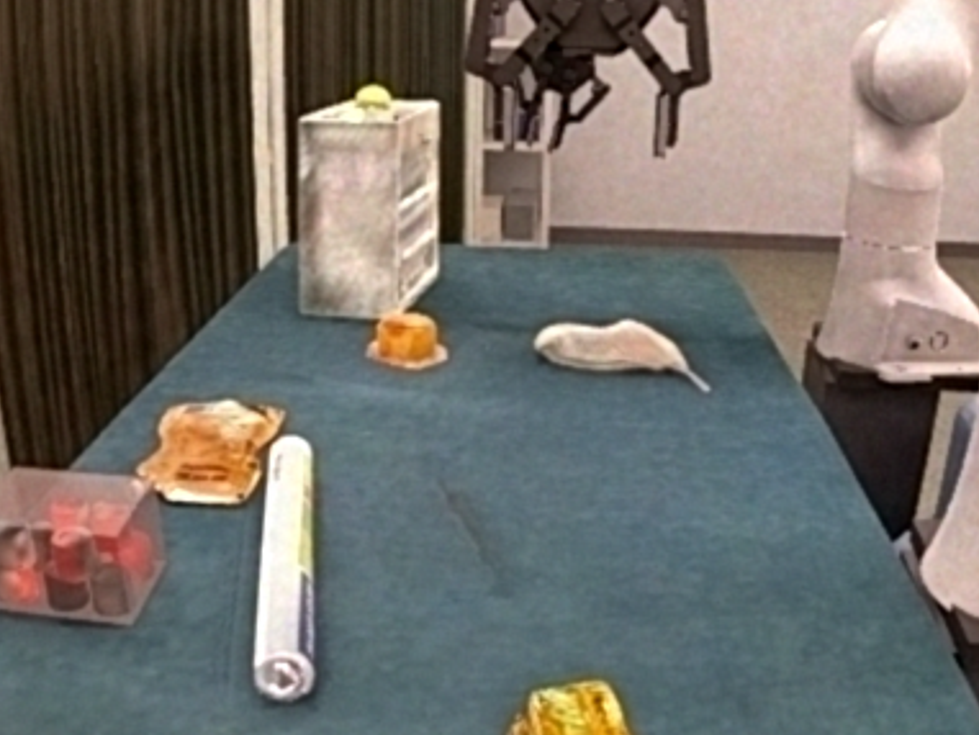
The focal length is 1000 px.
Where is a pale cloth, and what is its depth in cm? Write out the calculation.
Location: (599, 355)
Opposite edges: (542, 332), (683, 359)
Apparent span = √((683 − 542)² + (359 − 332)²) = 144 px
True span ≈ 16.1 cm
Distance from the camera = focal length × true span / apparent span = 1000 × 16.1 / 144 = 111.8 cm
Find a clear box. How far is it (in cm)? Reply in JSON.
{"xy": [39, 515], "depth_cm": 62.4}
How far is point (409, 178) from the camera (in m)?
1.294
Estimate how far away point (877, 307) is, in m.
1.046
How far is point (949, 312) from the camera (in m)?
1.041
